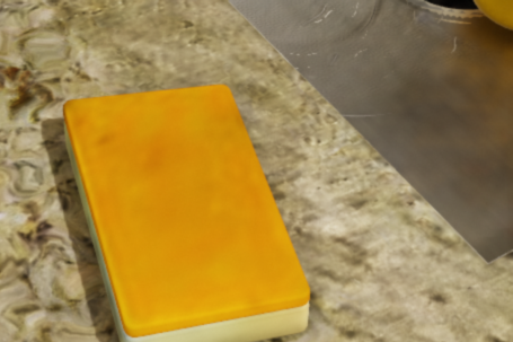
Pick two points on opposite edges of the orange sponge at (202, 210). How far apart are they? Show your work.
Physical size: about 7.1 cm
Edges: (92, 241), (271, 192)
Apparent size = sqrt((271 - 92)^2 + (241 - 192)^2) = 186 px
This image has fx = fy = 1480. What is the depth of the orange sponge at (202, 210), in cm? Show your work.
Distance from the camera = focal length * physical size / apparent size = 1480 * 7.1 / 186 = 56.5 cm
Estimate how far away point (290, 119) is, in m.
0.620
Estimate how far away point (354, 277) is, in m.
0.566
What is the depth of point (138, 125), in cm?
58.3
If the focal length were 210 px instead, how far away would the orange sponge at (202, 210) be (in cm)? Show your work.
Distance from the camera = focal length * physical size / apparent size = 210 * 7.1 / 186 = 8.0 cm
